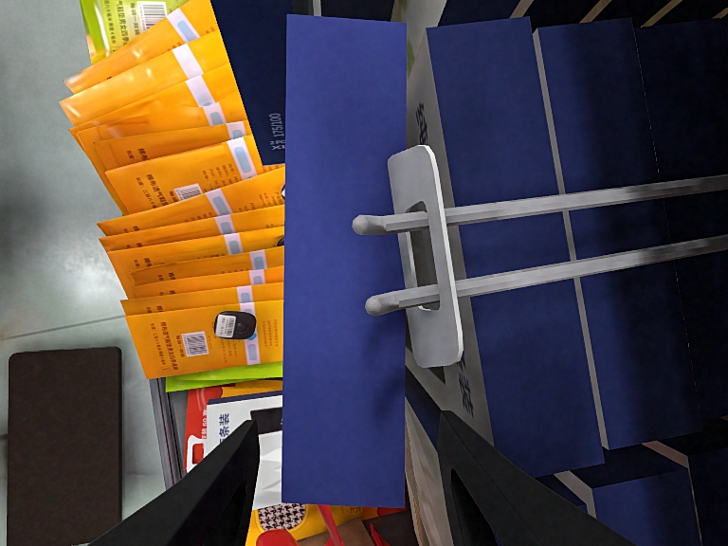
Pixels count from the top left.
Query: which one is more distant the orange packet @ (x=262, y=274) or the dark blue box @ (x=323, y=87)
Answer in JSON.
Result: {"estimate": "orange packet"}
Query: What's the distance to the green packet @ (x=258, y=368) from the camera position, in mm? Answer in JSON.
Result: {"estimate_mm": 528}
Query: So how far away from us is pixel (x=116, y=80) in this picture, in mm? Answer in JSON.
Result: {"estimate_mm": 393}
